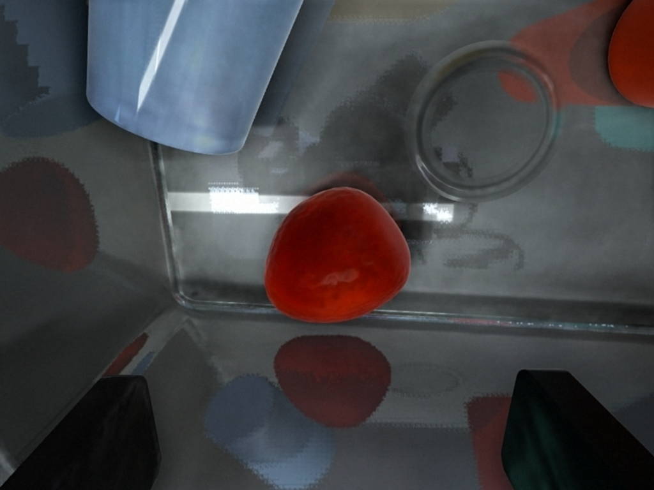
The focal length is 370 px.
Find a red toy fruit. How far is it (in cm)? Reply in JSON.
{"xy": [359, 254], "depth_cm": 9.4}
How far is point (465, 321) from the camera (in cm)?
13.6
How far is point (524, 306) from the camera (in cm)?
13.4
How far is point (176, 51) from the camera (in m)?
0.07
